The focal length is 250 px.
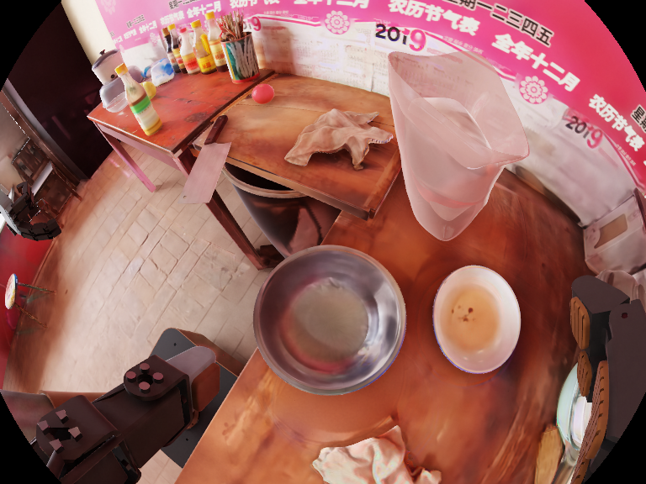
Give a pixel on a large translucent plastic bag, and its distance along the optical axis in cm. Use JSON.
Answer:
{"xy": [463, 90], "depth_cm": 32.9}

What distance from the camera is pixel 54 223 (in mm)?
310

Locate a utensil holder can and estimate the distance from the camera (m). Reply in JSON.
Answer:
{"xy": [237, 61], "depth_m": 0.577}

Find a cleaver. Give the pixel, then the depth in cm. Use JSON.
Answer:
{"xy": [203, 186], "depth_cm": 45.8}

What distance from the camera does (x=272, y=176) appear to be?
48.3 cm

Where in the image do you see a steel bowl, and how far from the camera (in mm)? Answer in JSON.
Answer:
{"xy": [310, 323], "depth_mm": 398}

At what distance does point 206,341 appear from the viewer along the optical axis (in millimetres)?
939

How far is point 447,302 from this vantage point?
1.292ft

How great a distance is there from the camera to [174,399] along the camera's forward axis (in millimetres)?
62

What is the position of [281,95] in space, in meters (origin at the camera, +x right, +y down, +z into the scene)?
(-0.119, -0.421, 0.611)

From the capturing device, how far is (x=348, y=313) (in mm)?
403

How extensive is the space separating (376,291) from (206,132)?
0.57 meters

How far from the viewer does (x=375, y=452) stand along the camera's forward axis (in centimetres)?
27.4

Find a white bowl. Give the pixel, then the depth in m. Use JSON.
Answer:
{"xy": [486, 298], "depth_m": 0.396}

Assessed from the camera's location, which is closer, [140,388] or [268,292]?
[140,388]

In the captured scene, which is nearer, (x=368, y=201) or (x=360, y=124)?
(x=368, y=201)

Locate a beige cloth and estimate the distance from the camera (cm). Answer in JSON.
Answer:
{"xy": [353, 138], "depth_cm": 44.7}

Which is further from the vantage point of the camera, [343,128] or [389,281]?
[343,128]

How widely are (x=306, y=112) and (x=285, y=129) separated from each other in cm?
8.5

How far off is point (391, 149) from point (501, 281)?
0.36m

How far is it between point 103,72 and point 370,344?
157.0cm

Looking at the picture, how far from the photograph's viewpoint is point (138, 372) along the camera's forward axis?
0.194ft

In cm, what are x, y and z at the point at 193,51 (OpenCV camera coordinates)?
(-50.0, -73.3, 64.9)
